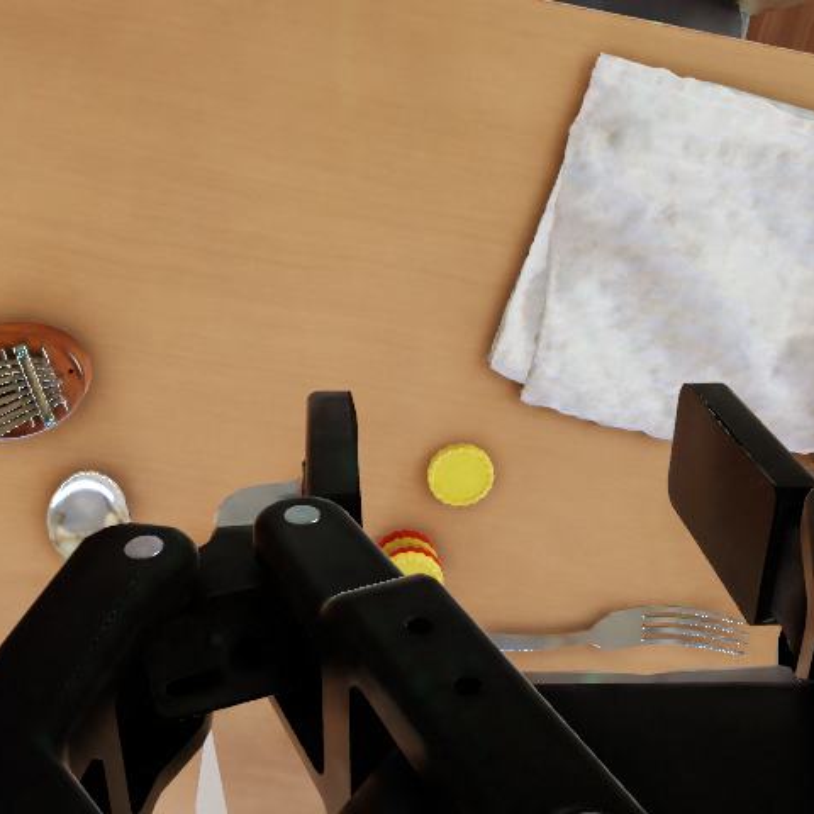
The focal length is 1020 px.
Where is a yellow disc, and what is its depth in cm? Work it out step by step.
Pixel: (465, 470)
Opposite edges: (427, 473), (493, 473)
Size in pixels = 493 - 427 = 66 px
True size ≈ 3.3 cm
Distance from the camera = focal length × true size / size in pixels = 1020 × 3.3 / 66 = 51.0 cm
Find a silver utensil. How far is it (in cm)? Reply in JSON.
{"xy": [621, 623], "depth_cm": 54.1}
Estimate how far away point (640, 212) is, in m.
0.45
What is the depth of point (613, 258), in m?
0.46
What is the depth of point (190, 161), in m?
0.44
